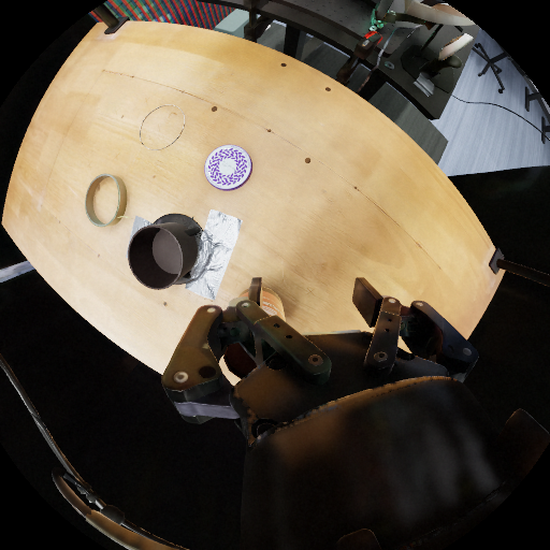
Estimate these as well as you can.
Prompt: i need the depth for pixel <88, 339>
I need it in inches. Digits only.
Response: 21

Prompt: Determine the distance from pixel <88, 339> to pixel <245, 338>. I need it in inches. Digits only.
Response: 29

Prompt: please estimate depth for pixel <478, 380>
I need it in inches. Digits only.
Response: 12

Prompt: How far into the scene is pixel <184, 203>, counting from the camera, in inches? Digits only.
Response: 11

